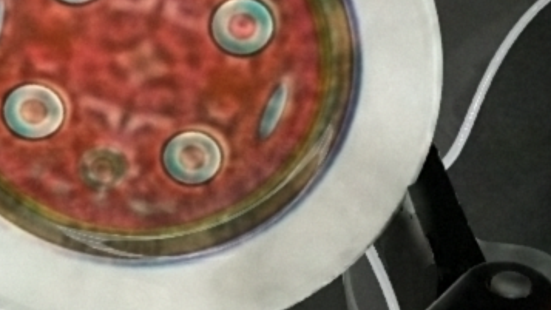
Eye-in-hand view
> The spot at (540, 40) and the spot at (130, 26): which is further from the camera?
The farther one is the spot at (540, 40).
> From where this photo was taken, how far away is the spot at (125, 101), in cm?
I'd say 16.8 centimeters.
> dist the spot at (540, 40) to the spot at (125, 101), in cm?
Best guess: 12.2 centimeters.
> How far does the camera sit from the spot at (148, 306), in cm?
It's roughly 17.7 centimeters from the lens.
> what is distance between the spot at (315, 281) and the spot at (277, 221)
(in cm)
Just about 1.1 centimeters.
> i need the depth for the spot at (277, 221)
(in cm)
Its depth is about 17.6 centimeters.
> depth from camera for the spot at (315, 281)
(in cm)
Roughly 17.3 centimeters.
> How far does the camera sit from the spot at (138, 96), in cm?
Roughly 16.7 centimeters from the viewpoint.
